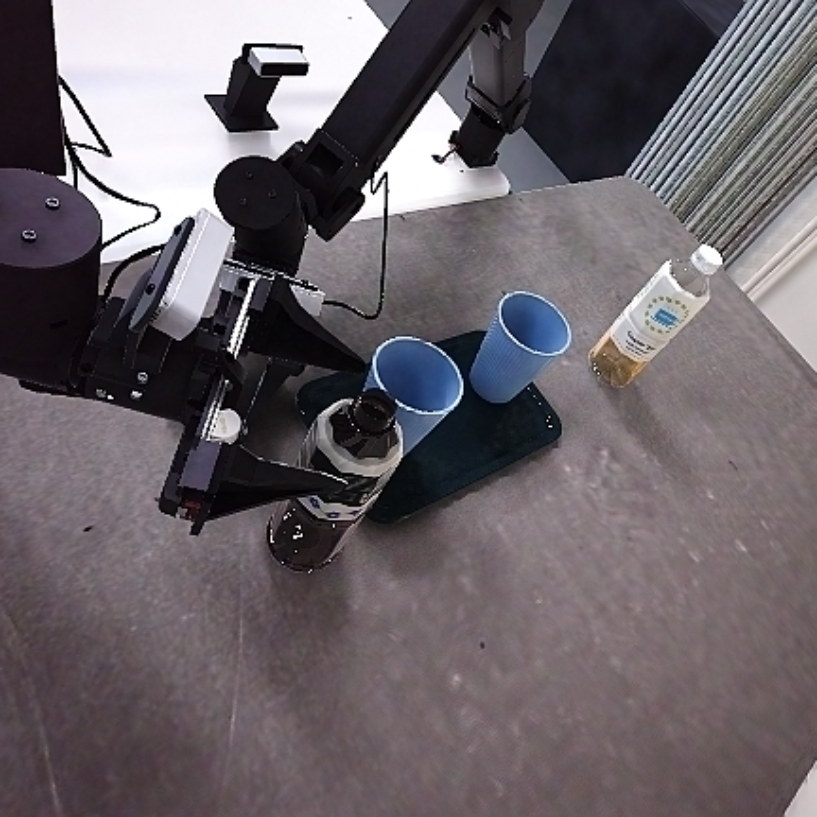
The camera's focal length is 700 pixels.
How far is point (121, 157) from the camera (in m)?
0.726
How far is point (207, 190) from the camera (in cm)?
75.7
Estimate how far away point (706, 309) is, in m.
1.093
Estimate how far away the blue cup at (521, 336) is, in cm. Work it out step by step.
Real span ≈ 12.3 cm
Opposite edges: (472, 385), (554, 304)
Span in the image = √((554 − 472)² + (385 − 304)²) = 115 px
Depth = focal length × real span / span in the image = 700 × 12.3 / 115 = 74.9 cm
